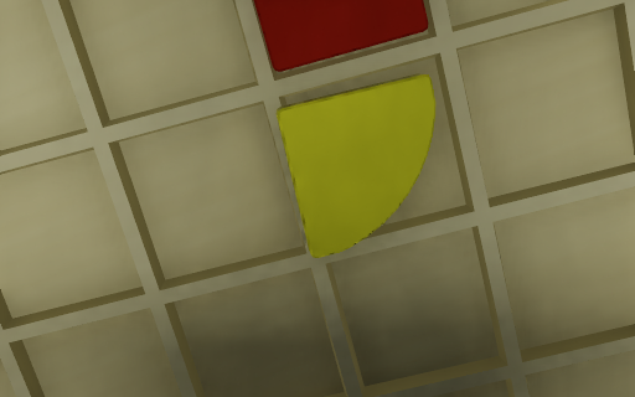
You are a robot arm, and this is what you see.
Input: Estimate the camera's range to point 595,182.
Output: About 0.110 metres.
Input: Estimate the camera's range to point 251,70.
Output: Looks like 0.109 metres.
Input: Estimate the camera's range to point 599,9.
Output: Estimated at 0.103 metres.
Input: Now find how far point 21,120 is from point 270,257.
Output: Best guess: 0.048 metres.
